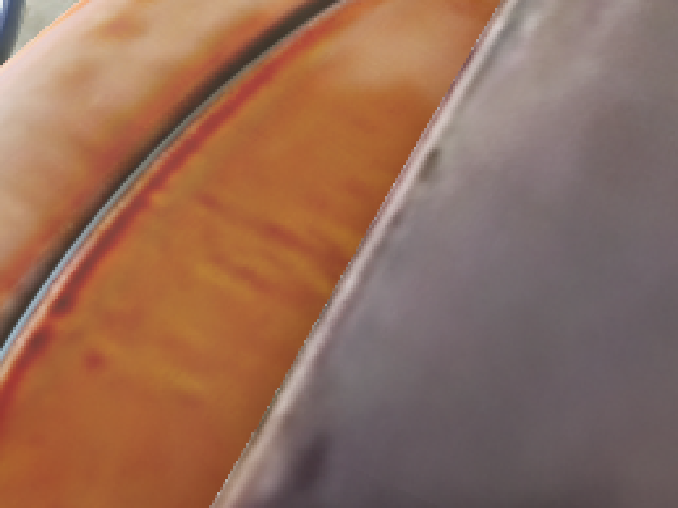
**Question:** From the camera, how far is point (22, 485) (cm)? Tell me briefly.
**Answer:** Approximately 12.8cm.

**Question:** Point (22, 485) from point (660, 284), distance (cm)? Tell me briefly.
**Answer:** It comes to 8.0cm.

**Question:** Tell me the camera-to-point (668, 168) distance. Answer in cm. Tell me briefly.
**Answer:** Its depth is about 12.7cm.

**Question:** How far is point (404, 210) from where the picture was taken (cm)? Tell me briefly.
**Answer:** It's about 13.5cm away.

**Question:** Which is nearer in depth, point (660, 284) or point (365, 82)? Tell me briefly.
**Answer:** Point (660, 284), I think.

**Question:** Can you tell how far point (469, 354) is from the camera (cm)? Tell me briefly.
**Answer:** Depth: 12.0cm.

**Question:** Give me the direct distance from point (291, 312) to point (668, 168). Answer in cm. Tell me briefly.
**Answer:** Estimated: 5.3cm.

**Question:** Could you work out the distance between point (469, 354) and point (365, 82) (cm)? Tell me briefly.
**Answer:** Close to 4.8cm.

